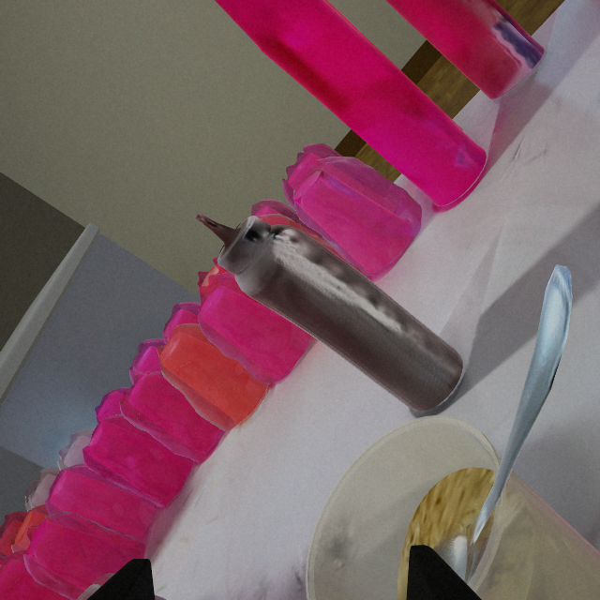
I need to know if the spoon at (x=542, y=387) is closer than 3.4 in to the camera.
No.
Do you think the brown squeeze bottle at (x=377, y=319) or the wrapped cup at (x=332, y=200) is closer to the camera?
The brown squeeze bottle.
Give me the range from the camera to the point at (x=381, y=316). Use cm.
About 46.0 cm.
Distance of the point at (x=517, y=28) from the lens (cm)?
About 66.9 cm.
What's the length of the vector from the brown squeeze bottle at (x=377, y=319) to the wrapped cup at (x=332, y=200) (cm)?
About 23.3 cm.
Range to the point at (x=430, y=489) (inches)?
About 12.0 in.
